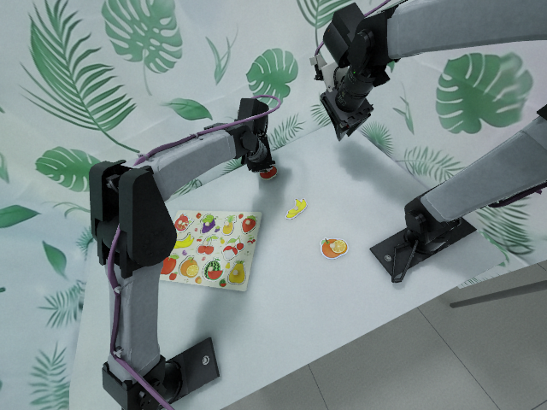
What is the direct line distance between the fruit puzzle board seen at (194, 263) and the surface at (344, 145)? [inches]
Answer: Approx. 23.2 inches.
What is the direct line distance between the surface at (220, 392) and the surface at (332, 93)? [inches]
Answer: Approx. 26.2 inches.
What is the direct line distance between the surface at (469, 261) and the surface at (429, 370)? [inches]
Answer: Approx. 31.1 inches.
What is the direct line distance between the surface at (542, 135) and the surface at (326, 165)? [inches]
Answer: Approx. 19.0 inches.
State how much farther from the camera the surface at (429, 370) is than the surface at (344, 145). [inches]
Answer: Approx. 8.2 inches.
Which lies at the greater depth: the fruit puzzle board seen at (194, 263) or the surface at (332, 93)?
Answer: The fruit puzzle board seen at (194, 263).
